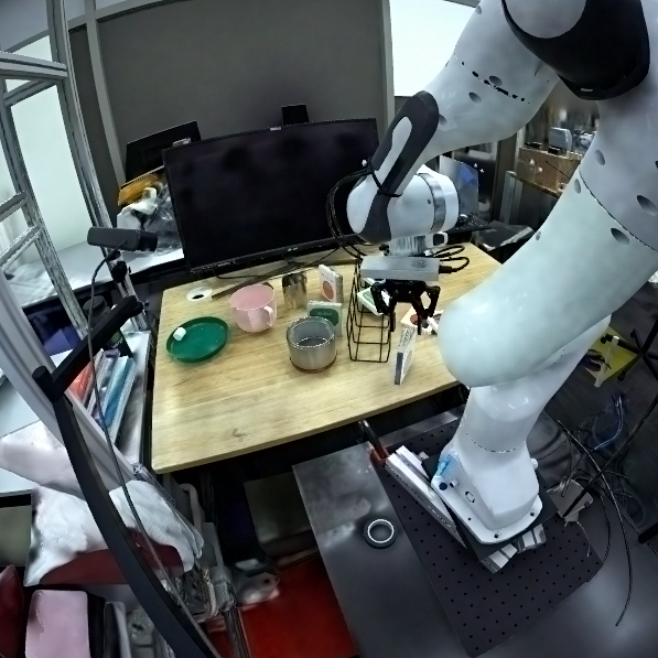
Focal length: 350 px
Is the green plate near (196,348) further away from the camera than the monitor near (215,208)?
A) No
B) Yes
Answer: A) No
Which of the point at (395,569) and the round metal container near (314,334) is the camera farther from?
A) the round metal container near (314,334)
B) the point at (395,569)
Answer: A) the round metal container near (314,334)
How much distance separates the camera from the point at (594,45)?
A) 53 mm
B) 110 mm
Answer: B) 110 mm
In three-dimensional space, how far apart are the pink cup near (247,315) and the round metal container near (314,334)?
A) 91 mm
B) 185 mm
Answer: B) 185 mm
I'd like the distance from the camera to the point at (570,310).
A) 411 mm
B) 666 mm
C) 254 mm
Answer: C) 254 mm
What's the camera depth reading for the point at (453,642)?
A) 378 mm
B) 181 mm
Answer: A) 378 mm
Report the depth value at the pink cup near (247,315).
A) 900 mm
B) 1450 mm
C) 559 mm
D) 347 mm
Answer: A) 900 mm
